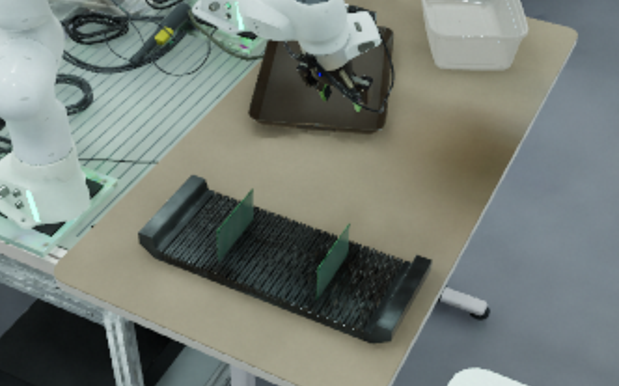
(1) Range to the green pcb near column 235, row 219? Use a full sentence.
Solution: The z-distance from the camera to the green pcb near column 235, row 219 is 166 centimeters.
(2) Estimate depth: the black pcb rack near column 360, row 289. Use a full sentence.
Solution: The black pcb rack near column 360, row 289 sits 162 centimeters from the camera.
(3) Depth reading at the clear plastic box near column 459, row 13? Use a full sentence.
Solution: The camera is separated from the clear plastic box near column 459, row 13 by 230 centimeters.
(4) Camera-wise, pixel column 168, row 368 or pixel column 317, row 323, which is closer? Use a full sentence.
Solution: Between pixel column 168, row 368 and pixel column 317, row 323, the one more in the foreground is pixel column 317, row 323.
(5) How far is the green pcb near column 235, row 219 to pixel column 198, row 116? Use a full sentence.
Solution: The straight-line distance between the green pcb near column 235, row 219 and pixel column 198, row 116 is 62 centimeters.
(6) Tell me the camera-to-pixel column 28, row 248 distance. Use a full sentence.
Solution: Pixel column 28, row 248 has a depth from the camera of 188 centimeters.
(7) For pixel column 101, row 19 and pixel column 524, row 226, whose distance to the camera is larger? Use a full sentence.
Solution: Looking at pixel column 101, row 19 and pixel column 524, row 226, the one further back is pixel column 524, row 226.
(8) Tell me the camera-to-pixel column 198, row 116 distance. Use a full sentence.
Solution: The distance between the lens and pixel column 198, row 116 is 223 centimeters.
